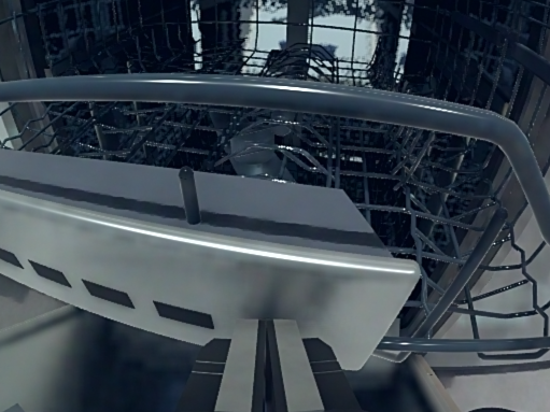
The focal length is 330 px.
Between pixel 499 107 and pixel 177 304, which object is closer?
pixel 177 304

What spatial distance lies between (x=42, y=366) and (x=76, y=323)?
0.121 m

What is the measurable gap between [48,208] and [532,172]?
0.099 meters

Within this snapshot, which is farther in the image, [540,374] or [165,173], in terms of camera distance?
[540,374]

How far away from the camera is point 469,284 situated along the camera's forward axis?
38.6 centimetres

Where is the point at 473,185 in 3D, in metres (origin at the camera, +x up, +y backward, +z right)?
(0.021, -0.344, 0.235)

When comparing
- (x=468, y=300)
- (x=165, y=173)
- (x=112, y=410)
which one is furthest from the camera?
(x=112, y=410)

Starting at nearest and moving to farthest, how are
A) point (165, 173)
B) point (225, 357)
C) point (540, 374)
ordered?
point (225, 357) < point (165, 173) < point (540, 374)

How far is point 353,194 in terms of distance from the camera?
2.580 ft

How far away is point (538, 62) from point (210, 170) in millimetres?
257

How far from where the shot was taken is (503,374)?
56.9 centimetres

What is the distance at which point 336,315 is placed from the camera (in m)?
0.069

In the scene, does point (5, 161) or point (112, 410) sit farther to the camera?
point (112, 410)

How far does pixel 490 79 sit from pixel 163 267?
38.9cm

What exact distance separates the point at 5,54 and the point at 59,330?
350mm

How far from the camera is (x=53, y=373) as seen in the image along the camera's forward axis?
0.243 metres

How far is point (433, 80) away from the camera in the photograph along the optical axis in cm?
48.4

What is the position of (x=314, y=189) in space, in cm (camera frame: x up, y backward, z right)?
(0.4, -8.6, 1.0)

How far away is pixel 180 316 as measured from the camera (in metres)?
0.082

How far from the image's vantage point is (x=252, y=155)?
12.32 inches

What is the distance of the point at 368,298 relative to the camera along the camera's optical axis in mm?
63

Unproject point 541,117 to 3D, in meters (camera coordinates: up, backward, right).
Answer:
(0.080, -0.239, 0.260)

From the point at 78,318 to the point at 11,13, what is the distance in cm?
40.0
